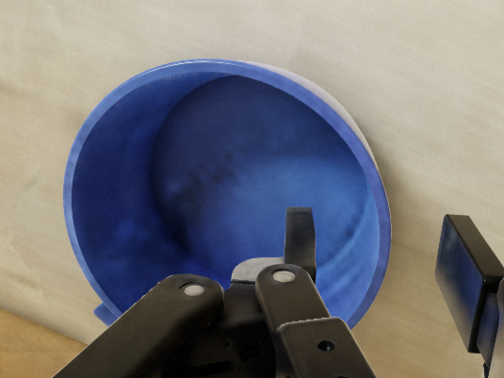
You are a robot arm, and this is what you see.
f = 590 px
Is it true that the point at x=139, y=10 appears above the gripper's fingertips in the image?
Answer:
Yes.
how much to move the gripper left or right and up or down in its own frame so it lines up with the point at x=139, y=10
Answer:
7.9 centimetres to the left, 5.7 centimetres up.
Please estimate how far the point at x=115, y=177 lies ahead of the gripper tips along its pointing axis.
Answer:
Approximately 5.4 centimetres.
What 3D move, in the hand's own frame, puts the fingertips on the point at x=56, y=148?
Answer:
12.1 centimetres to the left, 0.2 centimetres up, 8.5 centimetres forward.
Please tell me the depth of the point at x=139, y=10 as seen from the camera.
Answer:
Approximately 22.1 centimetres.
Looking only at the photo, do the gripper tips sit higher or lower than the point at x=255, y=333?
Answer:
Higher.
